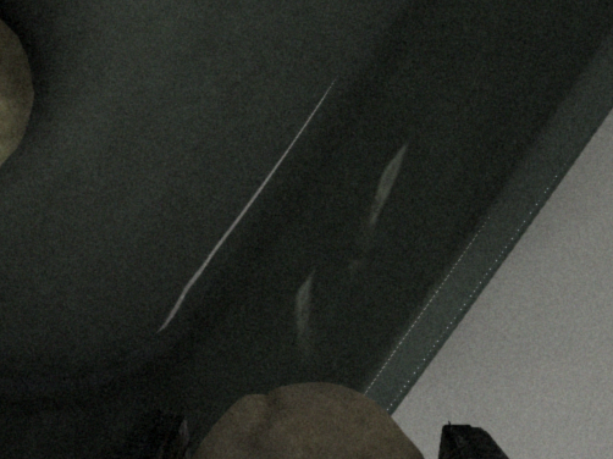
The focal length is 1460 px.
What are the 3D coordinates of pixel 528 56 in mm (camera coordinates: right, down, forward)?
(29, -23, 192)

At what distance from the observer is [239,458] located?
13.4 centimetres

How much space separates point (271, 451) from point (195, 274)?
12.7cm

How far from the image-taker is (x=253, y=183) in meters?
0.252

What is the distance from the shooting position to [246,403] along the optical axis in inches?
5.45

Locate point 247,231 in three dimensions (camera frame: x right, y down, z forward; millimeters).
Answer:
(-10, 0, 255)

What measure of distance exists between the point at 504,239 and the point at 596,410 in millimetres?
96

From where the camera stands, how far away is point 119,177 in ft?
0.828

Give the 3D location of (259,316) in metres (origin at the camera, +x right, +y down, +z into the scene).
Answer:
(-0.008, 0.014, 0.240)

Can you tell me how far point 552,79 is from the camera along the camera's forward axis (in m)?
0.184

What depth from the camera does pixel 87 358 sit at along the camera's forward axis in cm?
26.8

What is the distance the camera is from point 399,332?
0.636 ft

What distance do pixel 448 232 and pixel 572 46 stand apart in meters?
0.029

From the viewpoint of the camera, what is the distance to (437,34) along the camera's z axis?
0.730 ft

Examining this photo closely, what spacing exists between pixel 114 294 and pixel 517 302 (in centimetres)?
7.2

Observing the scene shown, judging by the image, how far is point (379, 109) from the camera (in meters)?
0.231

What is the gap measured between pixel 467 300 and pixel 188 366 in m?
0.079

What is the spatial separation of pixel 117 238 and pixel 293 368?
2.08 inches
